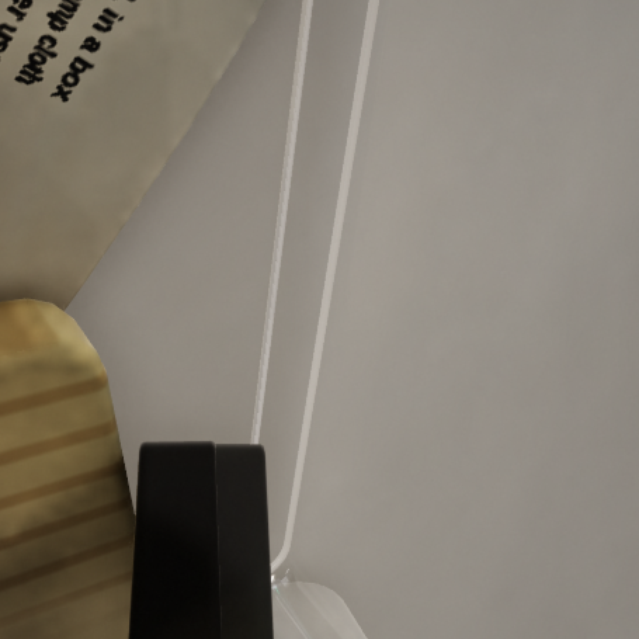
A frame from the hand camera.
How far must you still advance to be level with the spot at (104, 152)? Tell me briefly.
0.5 cm or so.

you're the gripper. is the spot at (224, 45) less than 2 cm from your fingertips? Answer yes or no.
No.

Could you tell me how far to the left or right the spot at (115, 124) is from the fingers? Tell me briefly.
Looks like 0.7 cm left.

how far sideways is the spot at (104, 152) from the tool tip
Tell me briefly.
0.8 cm left, roughly.

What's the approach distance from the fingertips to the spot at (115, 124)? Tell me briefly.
About 0.6 cm.

